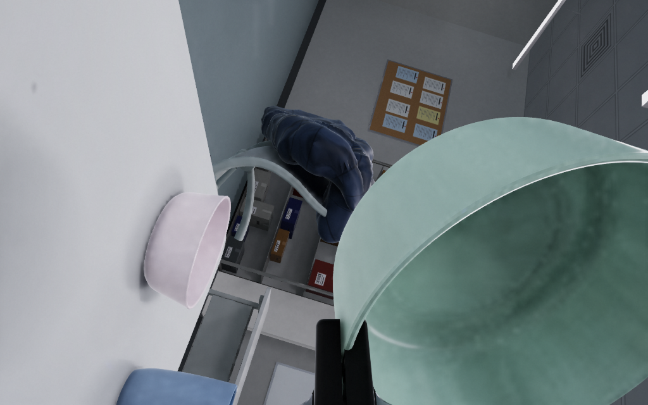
Q: I want to know how far the pink bowl at (176, 248) is from the chair at (300, 159).
1) 0.18 meters
2) 0.38 meters
3) 0.08 meters
4) 0.81 meters
A: 4
Q: I want to know how far the spot at pixel (423, 379) is from the spot at pixel (457, 294).
1) 0.03 meters
2) 0.02 meters
A: 1
Q: I want to know how far the spot at pixel (607, 269) is from the spot at pixel (538, 274).
1) 0.01 meters
2) 0.02 meters
A: 2
Q: I want to know how far the spot at pixel (538, 393) is from the spot at pixel (491, 219).
1) 0.01 meters
2) 0.02 meters
3) 0.04 meters
4) 0.07 meters
A: 4
Q: is the chair at (300, 159) further away than 0.6 meters from cam
1) No
2) Yes
A: 2
